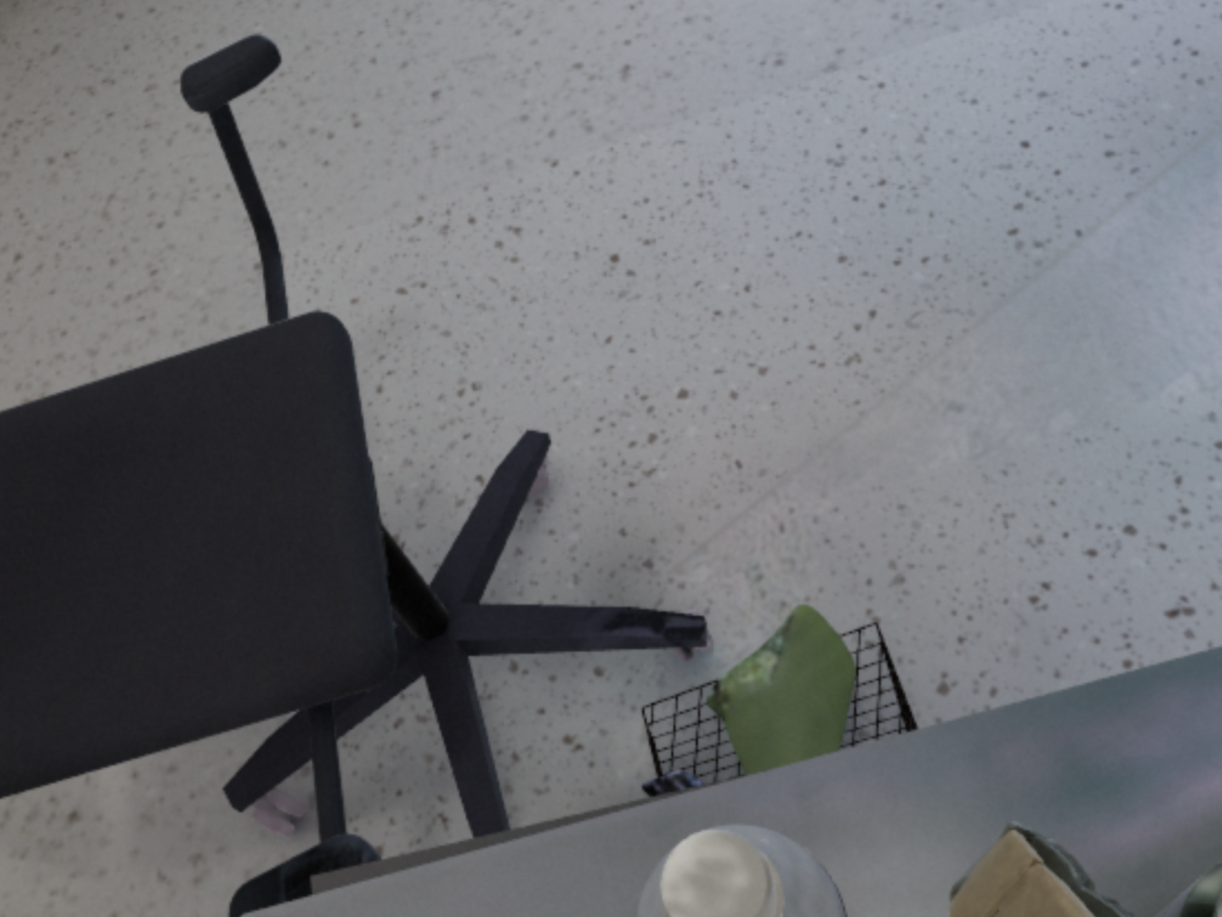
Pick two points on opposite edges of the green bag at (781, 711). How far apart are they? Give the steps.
Physical span ≈ 18.3 cm
Edge pixels: (736, 754), (847, 649)
Span in the image = √((847 − 736)² + (754 − 649)²) = 153 px
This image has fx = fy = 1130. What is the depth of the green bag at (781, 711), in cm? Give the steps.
Depth = focal length × physical span ÷ span in the image = 1130 × 18.3 ÷ 153 = 135.2 cm
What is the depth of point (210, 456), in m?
1.121
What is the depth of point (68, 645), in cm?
105.1
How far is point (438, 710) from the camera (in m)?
1.347
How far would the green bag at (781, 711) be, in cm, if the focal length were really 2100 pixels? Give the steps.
Depth = focal length × physical span ÷ span in the image = 2100 × 18.3 ÷ 153 = 251.2 cm
